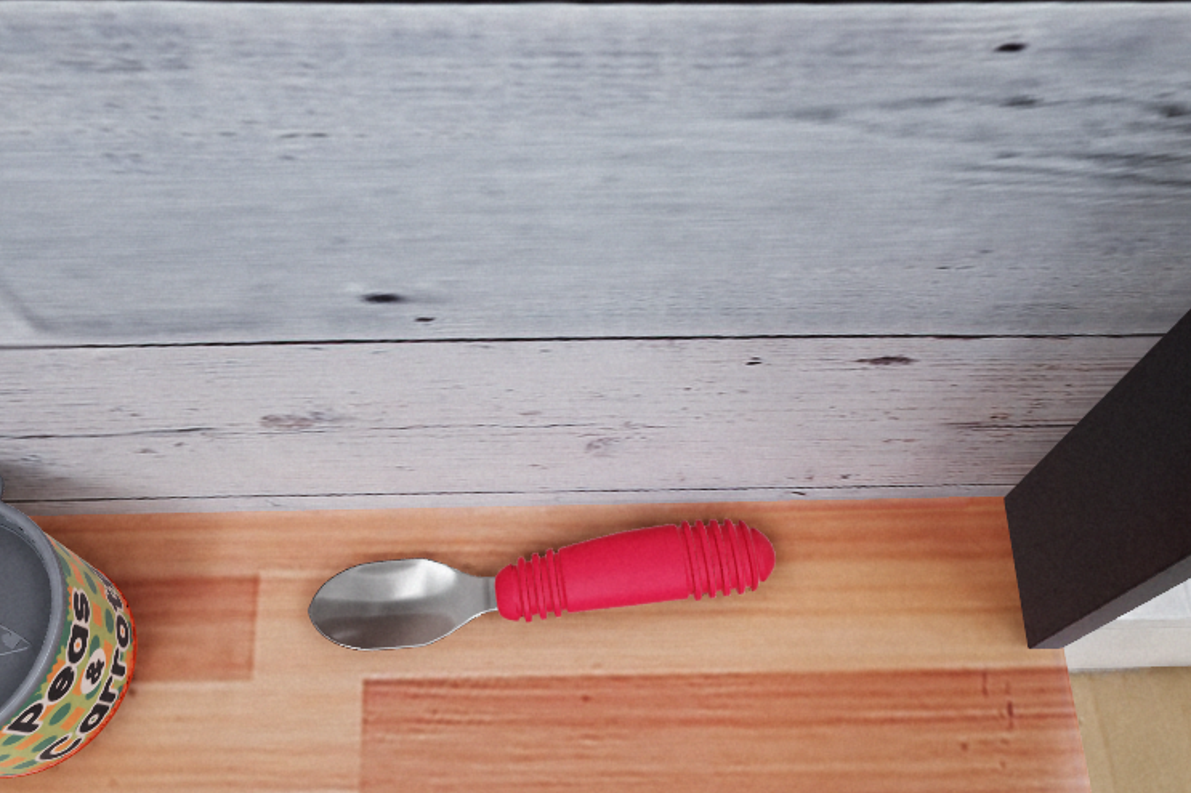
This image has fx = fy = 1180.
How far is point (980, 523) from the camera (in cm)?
37.0
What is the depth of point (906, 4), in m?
0.164
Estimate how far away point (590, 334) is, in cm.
25.8
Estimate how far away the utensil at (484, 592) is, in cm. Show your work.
Real size ~ 14.0 cm
Edge pixels: (309, 615), (775, 554)
Size in pixels = sqrt((775 - 309)**2 + (615 - 554)**2) = 470 px
Distance from the camera = focal length * real size / size in pixels = 1180 * 14.0 / 470 = 35.1 cm
